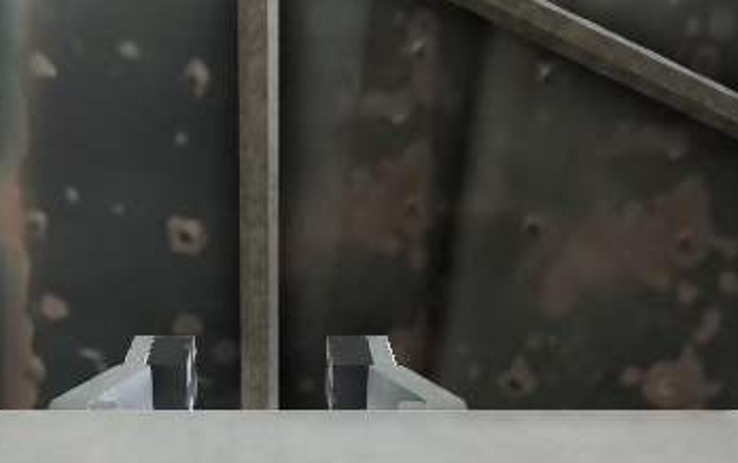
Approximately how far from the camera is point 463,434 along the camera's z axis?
0.125 meters

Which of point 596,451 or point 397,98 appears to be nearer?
point 596,451

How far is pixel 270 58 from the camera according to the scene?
17.9cm

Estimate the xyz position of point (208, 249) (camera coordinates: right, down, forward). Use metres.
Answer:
(-0.044, 0.005, 0.193)

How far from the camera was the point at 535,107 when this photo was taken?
0.199m

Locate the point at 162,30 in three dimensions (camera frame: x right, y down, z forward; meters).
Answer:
(-0.054, -0.053, 0.183)

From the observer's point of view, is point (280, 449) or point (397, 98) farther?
point (397, 98)

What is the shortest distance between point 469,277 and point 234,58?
8.7cm

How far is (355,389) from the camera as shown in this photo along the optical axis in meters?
0.166

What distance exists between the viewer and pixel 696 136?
20.5 cm

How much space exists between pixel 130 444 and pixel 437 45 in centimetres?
12.8

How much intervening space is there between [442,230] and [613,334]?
5.7 cm

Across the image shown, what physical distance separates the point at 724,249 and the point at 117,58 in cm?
17.2

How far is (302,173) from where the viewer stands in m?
0.193

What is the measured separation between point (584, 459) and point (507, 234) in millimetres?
89

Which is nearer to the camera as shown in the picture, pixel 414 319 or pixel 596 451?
pixel 596 451

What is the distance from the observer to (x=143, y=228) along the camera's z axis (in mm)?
190

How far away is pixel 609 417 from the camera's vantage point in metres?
0.135

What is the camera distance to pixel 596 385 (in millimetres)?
213

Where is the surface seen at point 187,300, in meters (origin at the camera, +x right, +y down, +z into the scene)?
(-0.050, 0.019, 0.195)

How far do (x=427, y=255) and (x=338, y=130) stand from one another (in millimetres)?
42
